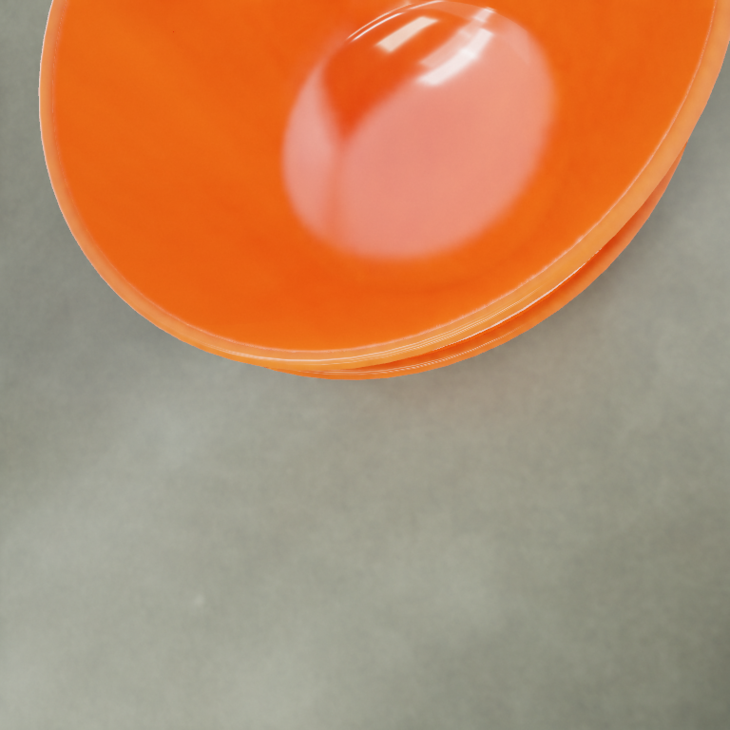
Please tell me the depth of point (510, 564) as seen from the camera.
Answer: 17.6 cm
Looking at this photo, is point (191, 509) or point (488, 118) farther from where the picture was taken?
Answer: Point (191, 509)
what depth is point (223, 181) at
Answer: 16.6 cm
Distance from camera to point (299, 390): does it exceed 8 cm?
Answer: Yep
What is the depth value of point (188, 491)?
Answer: 19.8 cm
